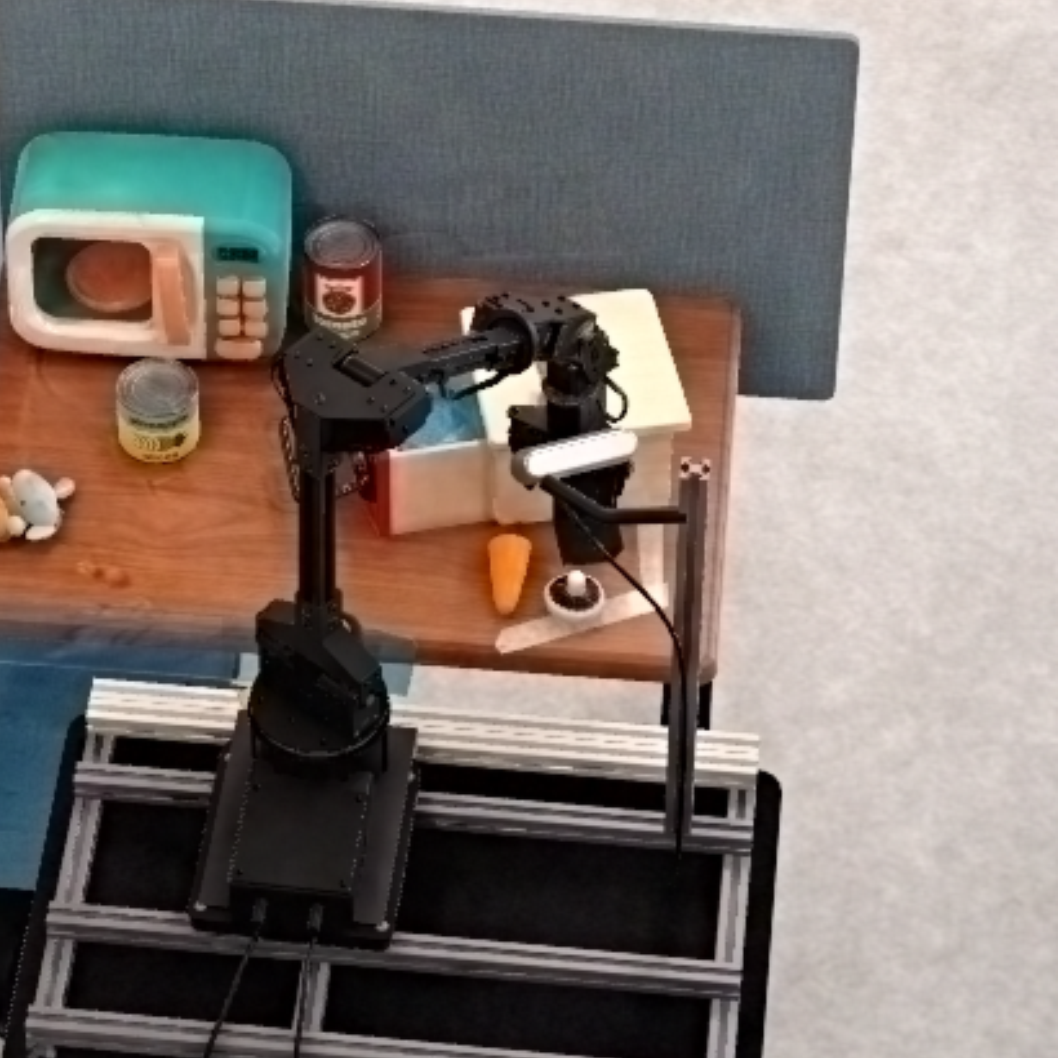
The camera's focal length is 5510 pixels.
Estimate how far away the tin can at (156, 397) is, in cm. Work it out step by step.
Actual span: about 8.3 cm
Edge pixels: (155, 358), (160, 464)
Apparent span = sqrt((160 - 155)^2 + (464 - 358)^2) = 106 px
Distance from the camera = focal length * actual span / apparent span = 5510 * 8.3 / 106 = 431.4 cm
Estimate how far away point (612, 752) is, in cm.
403.6
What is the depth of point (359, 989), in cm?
393.3
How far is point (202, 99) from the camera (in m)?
4.36
